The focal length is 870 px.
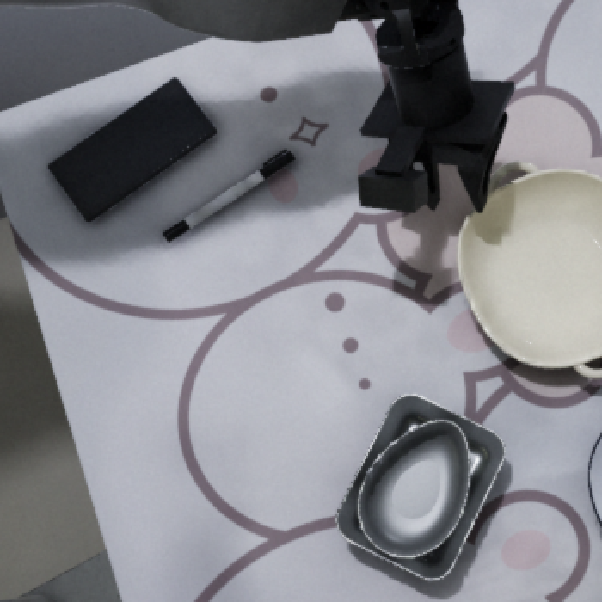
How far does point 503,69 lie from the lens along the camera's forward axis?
32.96 inches

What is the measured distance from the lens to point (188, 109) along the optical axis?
86.2 centimetres

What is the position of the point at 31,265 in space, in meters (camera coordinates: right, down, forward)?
(-0.247, -0.030, 0.851)

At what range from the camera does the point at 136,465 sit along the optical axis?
2.576 feet

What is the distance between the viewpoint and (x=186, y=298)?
820 millimetres

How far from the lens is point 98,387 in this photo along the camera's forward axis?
2.655 ft

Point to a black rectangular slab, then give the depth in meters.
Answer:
(152,143), 0.857 meters

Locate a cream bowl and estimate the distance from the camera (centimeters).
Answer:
(528, 258), 78.0 centimeters

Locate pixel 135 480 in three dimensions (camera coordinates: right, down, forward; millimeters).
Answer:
(-145, 161, 781)

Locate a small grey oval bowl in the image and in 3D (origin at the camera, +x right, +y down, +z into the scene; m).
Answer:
(406, 494), at (0.089, 0.164, 0.718)

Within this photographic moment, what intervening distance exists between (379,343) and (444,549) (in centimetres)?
19.3

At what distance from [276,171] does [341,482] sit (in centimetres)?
29.5

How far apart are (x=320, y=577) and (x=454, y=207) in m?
0.355

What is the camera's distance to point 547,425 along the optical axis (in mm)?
741

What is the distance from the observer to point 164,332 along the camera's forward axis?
2.673ft

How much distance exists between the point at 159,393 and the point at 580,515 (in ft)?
1.275

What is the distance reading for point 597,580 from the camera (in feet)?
2.296
